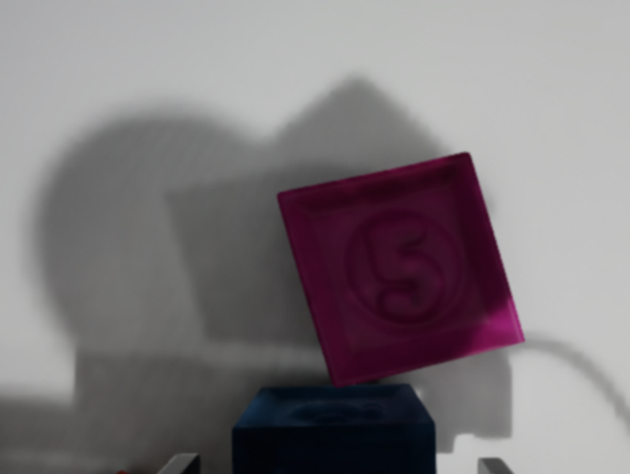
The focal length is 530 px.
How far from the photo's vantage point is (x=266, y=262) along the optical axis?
0.644 ft

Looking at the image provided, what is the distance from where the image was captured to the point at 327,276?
0.145 meters

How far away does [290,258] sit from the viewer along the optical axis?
0.642 feet

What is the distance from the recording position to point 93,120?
203mm

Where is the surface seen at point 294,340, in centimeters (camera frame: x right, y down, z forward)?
(-0.7, 3.8, 19.3)

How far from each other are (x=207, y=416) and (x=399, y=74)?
14.4 centimetres

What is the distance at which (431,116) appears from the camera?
197 millimetres

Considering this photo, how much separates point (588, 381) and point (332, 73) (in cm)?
14.8

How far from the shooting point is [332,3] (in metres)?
0.202

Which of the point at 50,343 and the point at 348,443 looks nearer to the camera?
the point at 348,443

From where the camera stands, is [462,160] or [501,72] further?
[501,72]

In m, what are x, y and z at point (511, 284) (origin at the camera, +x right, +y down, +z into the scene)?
(0.073, 0.017, 0.191)

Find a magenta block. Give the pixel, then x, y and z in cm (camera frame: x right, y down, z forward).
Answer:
[394, 288], at (2.2, 1.4, 14.4)

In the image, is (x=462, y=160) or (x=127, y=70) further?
(x=127, y=70)

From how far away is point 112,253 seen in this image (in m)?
0.199

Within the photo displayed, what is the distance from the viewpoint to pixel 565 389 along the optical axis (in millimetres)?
187

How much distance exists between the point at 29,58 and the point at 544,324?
21.4 centimetres

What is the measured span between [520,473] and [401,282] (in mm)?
99
